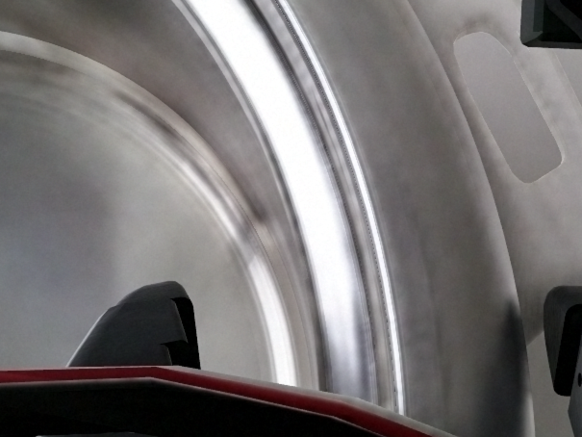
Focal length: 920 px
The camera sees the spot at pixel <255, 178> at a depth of 16.1 cm.
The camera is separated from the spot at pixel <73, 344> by 19.6 cm.
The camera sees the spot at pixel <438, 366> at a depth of 9.3 cm.
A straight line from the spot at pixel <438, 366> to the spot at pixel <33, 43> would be 14.2 cm long.
